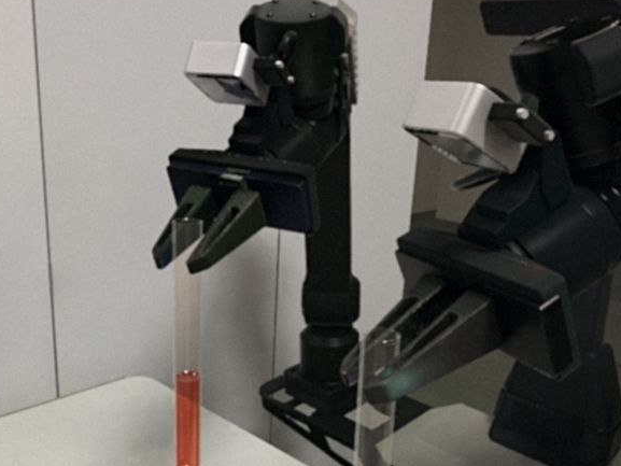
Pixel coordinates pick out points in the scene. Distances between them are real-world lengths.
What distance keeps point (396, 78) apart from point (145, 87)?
56.3 centimetres

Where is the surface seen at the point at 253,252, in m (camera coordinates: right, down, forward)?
(-0.094, 0.034, 1.127)

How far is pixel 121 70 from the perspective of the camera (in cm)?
89.8

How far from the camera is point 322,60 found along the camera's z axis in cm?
48.0

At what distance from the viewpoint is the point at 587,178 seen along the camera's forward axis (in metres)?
0.313

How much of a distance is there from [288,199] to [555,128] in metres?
0.186

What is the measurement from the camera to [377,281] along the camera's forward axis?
140.6 centimetres

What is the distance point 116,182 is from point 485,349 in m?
0.729

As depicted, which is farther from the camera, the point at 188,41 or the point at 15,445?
the point at 188,41

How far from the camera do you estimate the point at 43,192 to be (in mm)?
856

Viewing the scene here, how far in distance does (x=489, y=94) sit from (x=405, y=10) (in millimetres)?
1103

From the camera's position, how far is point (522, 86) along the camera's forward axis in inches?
12.41

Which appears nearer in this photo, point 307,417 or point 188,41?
point 307,417

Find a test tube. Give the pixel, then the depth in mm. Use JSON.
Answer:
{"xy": [370, 441], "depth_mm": 292}

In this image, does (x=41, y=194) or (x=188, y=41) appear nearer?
(x=41, y=194)

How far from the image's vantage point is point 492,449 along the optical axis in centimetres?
74.1

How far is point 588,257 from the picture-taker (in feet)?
0.990

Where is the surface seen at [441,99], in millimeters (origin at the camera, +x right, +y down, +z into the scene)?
(56, -56, 274)
